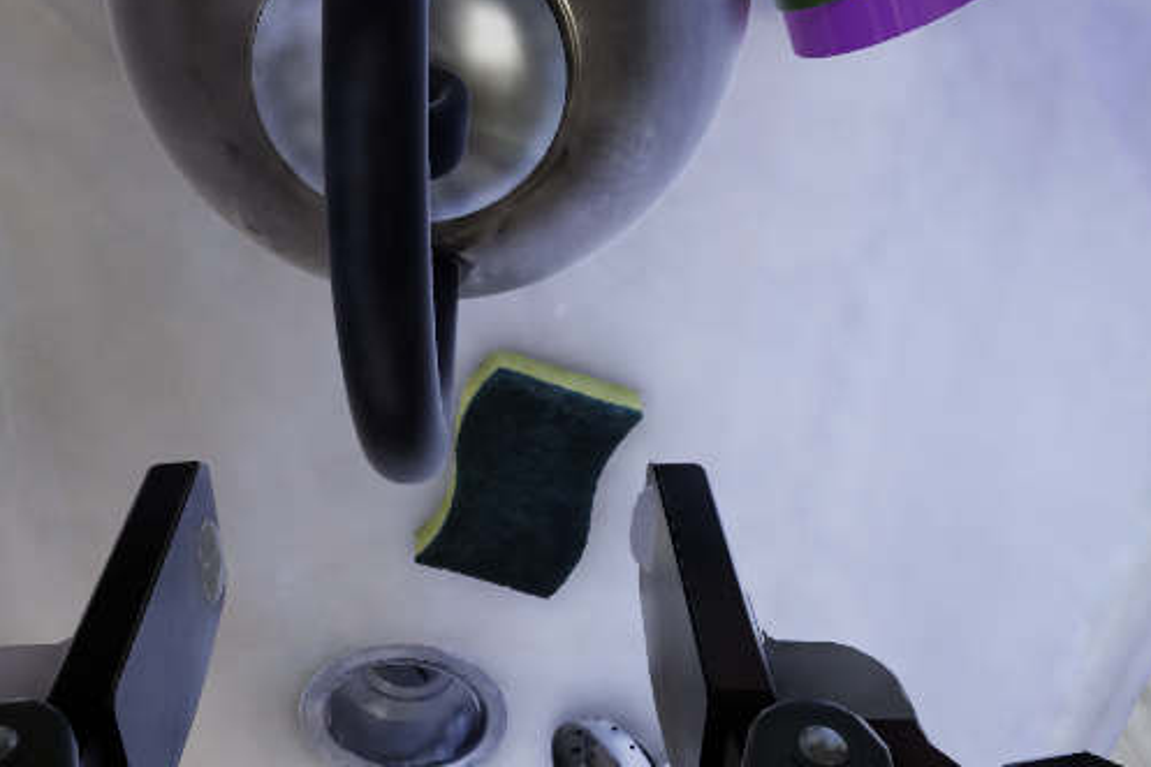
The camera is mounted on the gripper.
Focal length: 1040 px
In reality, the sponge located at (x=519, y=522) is 6.6cm wide.
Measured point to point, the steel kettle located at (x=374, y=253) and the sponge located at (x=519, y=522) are 32.8cm apart.
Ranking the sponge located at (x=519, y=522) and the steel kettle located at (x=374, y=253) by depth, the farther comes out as the sponge.
